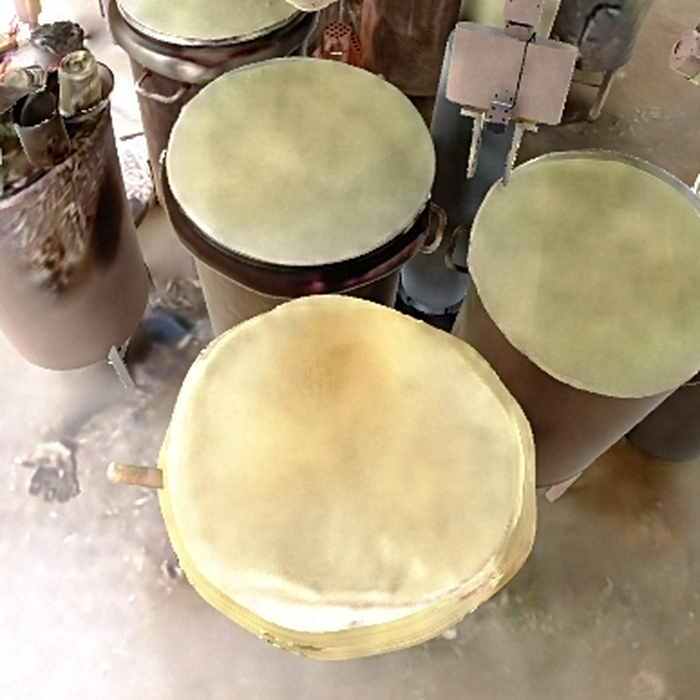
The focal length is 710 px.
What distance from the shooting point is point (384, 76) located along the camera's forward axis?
2.02 meters

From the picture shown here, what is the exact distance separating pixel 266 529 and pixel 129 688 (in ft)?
3.11

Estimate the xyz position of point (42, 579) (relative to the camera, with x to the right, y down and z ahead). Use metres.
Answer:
(-0.696, 0.542, 1.461)

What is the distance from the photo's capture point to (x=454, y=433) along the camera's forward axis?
781mm

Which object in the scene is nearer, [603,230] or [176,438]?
[176,438]

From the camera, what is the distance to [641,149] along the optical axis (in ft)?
6.94

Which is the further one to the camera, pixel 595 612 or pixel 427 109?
pixel 427 109

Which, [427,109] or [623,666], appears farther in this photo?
[427,109]

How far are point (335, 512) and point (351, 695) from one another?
2.876ft

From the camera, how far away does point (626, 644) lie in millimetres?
1445

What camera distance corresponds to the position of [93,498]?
1.56m

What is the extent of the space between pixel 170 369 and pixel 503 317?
1030mm

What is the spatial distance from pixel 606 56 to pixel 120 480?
1.83 m

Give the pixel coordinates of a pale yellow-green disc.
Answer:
(577, 264)

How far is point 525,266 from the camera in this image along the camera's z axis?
3.054 feet

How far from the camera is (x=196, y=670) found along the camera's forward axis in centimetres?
140.9

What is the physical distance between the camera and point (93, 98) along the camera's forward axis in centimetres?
103.6

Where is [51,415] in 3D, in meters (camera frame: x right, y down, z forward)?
(-0.728, 0.180, 1.630)
